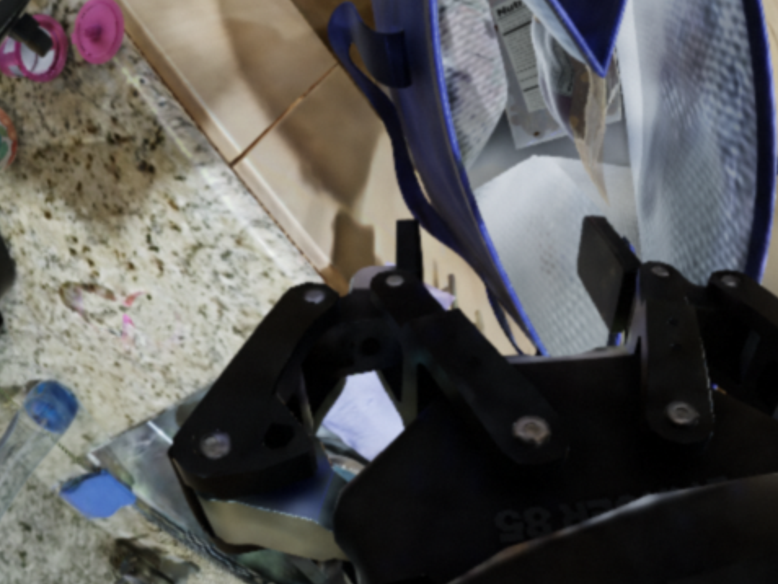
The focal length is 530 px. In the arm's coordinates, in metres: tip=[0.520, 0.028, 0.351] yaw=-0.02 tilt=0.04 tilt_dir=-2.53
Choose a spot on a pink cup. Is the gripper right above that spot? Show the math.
Pink cup: at (100, 48)
Spot straight below the gripper: (446, 73)
Offset right in the image ≈ -0.263 m
Offset up in the image ≈ 0.061 m
Image right, in the arm's axes = (cos(yaw), sin(yaw)) = (cos(-0.02), sin(-0.02)) = (1.000, -0.020)
Image up, in the arm's axes = (-sin(yaw), cos(yaw)) = (0.020, 1.000)
Move = offset right × image right + offset up × image up = -0.263 × (1.000, -0.020) + 0.061 × (0.020, 1.000) = (-0.262, 0.066) m
New position = tip + move = (0.520, 0.028) + (-0.262, 0.066) = (0.258, 0.094) m
Distance to move = √((-0.262)² + 0.066²) = 0.270 m
Lined up (within 0.02 m)? 0.270 ≥ 0.02, so no
